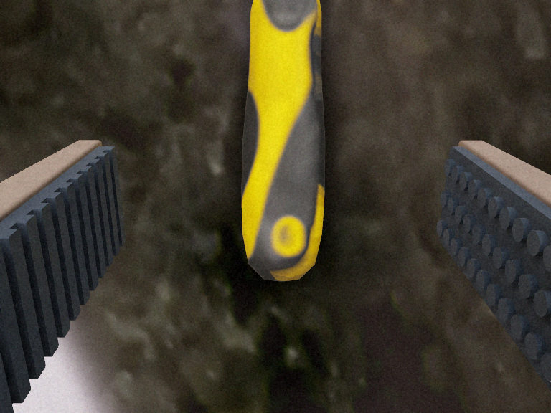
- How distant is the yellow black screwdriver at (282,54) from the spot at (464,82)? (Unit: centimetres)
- 5.7 cm.
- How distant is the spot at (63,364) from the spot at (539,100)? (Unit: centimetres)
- 16.0 cm.
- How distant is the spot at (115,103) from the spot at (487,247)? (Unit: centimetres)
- 11.2 cm.
